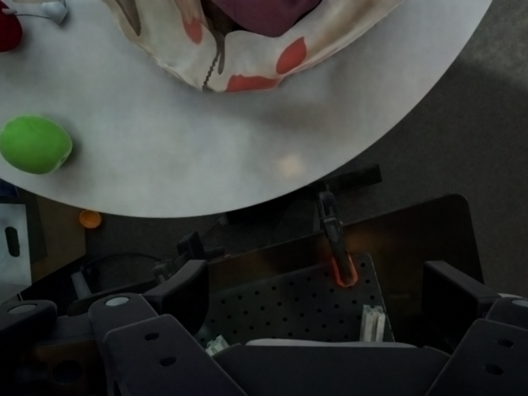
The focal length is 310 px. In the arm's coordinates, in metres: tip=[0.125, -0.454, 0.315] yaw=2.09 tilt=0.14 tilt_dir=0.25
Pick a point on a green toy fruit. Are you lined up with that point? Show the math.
Green toy fruit: pixel (43, 142)
Spot straight below the gripper: (313, 175)
Gap right in the picture ≈ -0.340 m
Gap up in the picture ≈ 0.047 m
Picture right, in the arm's axes = (cos(yaw), sin(yaw)) = (cos(2.09), sin(2.09)) = (-0.496, 0.868)
Picture up, in the arm's axes = (-sin(yaw), cos(yaw)) = (-0.868, -0.496)
Move = gap right × picture right + gap up × picture up = -0.340 × (-0.496, 0.868) + 0.047 × (-0.868, -0.496) = (0.128, -0.318) m
Target = tip + move = (0.125, -0.454) + (0.128, -0.318) = (0.253, -0.772) m
Distance to move = √(0.128² + (-0.318)²) = 0.343 m
Lined up (within 0.02 m)? 0.343 ≥ 0.02, so no
